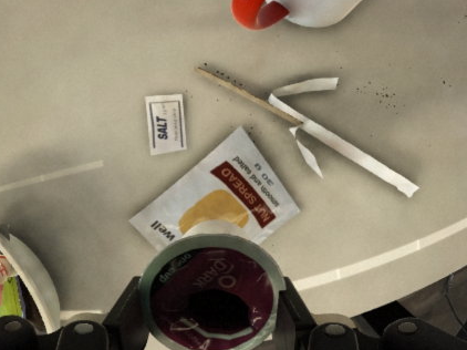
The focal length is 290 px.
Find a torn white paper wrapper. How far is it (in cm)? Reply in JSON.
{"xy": [351, 153], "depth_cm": 17.3}
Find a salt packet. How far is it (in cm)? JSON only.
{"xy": [164, 132], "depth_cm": 18.9}
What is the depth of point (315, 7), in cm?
15.2
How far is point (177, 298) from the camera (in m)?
0.09
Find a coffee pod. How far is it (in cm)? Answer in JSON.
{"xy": [193, 289], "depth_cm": 8.8}
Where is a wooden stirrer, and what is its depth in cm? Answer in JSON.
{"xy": [210, 76], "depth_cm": 18.5}
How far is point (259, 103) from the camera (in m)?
0.18
